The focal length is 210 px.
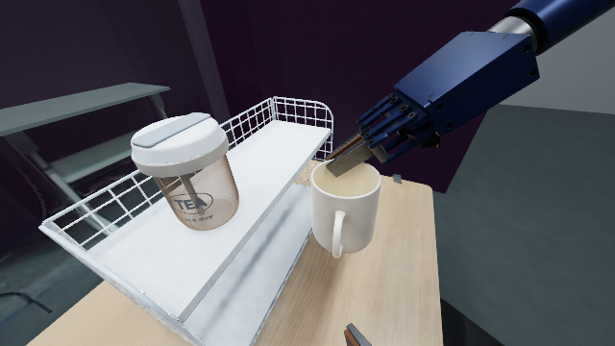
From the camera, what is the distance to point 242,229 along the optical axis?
237 mm

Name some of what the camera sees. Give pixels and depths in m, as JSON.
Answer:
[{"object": "translucent brown cup", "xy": [209, 173], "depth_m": 0.195}, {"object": "cream mug", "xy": [354, 202], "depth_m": 0.202}]

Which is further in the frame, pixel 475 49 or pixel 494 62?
pixel 475 49

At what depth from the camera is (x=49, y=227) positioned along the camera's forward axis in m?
0.191

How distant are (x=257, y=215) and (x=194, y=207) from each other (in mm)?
73

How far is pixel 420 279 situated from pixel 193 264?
38.7 cm

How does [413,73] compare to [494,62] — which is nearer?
[494,62]

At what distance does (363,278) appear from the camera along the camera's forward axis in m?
0.389

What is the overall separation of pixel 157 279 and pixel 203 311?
0.198m

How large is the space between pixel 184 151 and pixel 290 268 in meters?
0.315

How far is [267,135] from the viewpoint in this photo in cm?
42.9

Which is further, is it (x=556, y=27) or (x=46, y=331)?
(x=46, y=331)

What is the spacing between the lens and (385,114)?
23.3 centimetres

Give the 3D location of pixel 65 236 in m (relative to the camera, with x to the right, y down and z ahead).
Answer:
(-0.241, 0.064, 0.205)

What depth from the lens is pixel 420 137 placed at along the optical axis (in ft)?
0.653

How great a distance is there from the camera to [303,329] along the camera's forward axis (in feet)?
1.077

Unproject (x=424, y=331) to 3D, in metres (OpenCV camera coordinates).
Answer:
(0.183, 0.248, 0.322)

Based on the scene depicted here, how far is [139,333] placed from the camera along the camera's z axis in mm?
330
